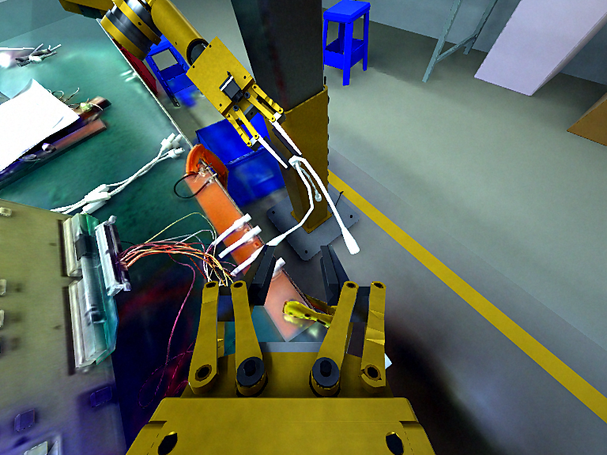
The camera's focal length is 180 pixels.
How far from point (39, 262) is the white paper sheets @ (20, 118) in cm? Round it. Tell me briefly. Best guess: 75 cm.
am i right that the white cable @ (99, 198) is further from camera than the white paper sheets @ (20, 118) nope
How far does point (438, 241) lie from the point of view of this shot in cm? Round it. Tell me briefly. It's 102 cm away.
